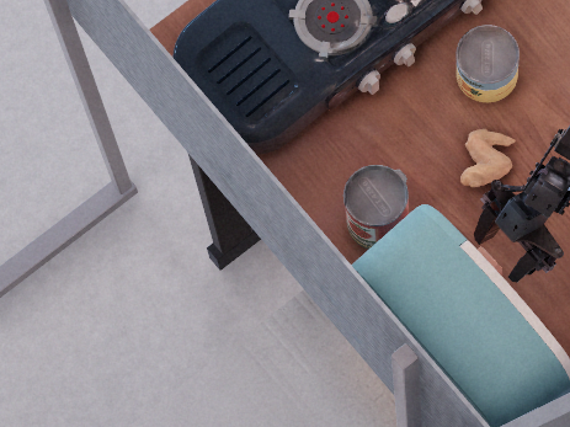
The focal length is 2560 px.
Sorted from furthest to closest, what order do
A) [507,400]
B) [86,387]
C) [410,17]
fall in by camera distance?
[86,387]
[410,17]
[507,400]

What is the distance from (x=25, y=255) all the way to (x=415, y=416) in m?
0.907

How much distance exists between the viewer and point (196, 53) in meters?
2.666

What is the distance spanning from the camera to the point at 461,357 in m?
2.432

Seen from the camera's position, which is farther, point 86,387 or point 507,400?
point 86,387

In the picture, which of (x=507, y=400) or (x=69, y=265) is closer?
(x=507, y=400)

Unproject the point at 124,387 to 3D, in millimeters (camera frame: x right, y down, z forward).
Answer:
(-207, 225, 3308)

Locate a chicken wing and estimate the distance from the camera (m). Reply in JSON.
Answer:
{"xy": [486, 155], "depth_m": 2.641}

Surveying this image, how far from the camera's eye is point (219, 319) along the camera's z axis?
3329 millimetres

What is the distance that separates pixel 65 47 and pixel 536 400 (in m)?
0.769

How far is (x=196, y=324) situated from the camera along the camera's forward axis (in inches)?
131.06

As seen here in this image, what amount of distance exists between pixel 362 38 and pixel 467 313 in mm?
361

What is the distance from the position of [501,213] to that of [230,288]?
3.041 ft

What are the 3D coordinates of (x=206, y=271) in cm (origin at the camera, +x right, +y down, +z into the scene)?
(-10.3, 7.6, 335.2)

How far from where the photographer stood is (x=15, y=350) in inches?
131.22

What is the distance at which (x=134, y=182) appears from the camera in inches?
133.78

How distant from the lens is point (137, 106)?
11.264 feet

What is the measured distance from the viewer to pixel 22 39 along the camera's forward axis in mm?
3475
